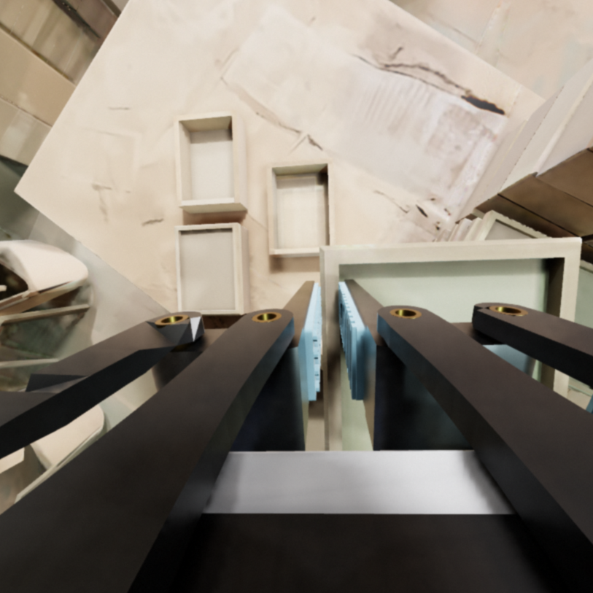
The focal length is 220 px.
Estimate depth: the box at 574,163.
Close to 7.7in.

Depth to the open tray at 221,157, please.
Somewhere near 19.4in.

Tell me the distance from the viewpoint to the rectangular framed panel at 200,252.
About 18.2in.

